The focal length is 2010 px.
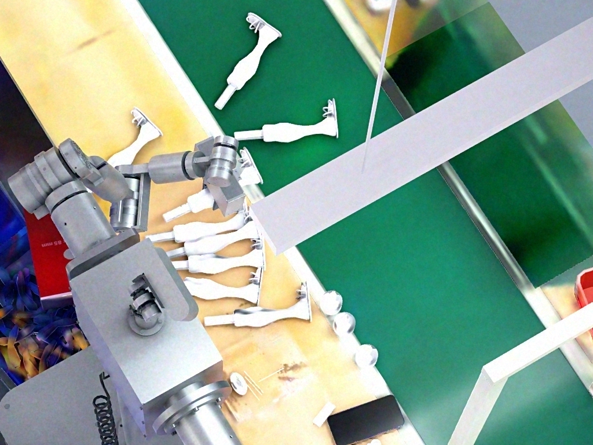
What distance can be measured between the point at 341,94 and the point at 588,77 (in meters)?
1.459

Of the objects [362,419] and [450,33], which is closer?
[362,419]

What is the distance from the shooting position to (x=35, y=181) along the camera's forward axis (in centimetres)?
393.3

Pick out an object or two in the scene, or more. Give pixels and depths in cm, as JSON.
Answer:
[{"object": "black phone", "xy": [365, 427], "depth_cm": 431.0}, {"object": "white cup", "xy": [237, 383], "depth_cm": 432.7}]

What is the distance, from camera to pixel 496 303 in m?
4.434

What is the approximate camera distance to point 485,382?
3.451 metres

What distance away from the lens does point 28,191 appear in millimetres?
3937

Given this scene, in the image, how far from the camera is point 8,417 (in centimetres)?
465.7

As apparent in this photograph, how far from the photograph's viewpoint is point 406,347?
14.411 ft

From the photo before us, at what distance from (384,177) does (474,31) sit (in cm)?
162.3

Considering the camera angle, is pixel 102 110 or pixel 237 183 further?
pixel 102 110

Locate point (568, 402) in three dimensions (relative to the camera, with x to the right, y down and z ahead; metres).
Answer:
(0.590, 0.390, 4.364)

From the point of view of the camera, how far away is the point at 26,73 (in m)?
4.570

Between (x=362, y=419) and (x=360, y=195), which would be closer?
(x=360, y=195)

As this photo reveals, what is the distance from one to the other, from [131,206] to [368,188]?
4.060ft

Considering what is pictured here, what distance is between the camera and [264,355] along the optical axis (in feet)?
14.325

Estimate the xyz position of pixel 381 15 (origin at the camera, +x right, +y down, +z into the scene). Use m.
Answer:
(0.196, -0.479, 4.652)

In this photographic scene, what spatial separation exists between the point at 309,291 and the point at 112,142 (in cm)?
56.4
